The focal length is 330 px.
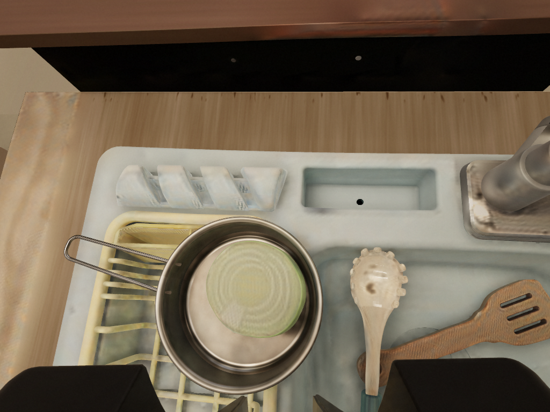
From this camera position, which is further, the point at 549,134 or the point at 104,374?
the point at 549,134

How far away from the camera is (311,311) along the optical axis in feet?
0.690

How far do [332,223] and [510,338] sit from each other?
162mm

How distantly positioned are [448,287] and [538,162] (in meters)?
0.132

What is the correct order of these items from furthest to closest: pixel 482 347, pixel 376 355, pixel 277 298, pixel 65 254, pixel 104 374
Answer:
1. pixel 482 347
2. pixel 376 355
3. pixel 65 254
4. pixel 277 298
5. pixel 104 374

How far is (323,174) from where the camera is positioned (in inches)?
10.15

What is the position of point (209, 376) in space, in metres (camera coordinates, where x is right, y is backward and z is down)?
(-0.038, -0.188, 0.097)

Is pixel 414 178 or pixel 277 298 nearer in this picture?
pixel 277 298

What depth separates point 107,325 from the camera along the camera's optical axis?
9.41 inches

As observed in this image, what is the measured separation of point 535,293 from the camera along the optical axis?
25.4 centimetres

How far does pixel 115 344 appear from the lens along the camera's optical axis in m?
0.248

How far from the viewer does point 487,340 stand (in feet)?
0.817

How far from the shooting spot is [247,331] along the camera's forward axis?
0.596ft

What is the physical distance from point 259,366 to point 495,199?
183 mm

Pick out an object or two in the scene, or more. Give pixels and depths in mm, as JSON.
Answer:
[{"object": "spaghetti spoon", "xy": [374, 271], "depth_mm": 243}, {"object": "brown wooden slotted spatula", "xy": [446, 342], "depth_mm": 251}, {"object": "green toy vegetable", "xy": [274, 303], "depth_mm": 179}]

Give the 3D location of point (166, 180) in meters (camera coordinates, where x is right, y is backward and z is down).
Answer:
(-0.077, -0.233, -0.018)

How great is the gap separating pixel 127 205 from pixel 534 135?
0.278 m

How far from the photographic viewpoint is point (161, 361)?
10.72 inches
